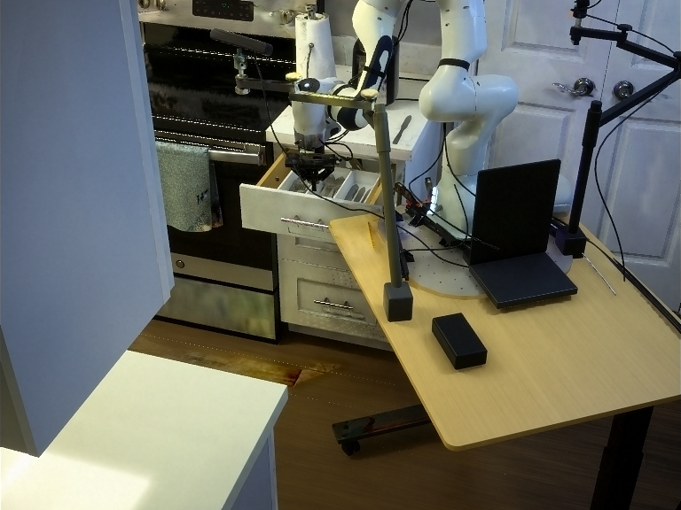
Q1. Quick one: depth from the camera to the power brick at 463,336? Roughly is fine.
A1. 182 cm

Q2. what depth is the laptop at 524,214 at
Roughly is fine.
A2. 203 cm

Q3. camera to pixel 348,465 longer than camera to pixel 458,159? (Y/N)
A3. Y

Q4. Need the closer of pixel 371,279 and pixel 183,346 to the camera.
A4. Pixel 371,279

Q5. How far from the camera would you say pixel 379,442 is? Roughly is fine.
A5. 275 cm

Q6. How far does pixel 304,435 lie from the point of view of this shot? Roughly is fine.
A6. 278 cm

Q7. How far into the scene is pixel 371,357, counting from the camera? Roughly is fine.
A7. 311 cm

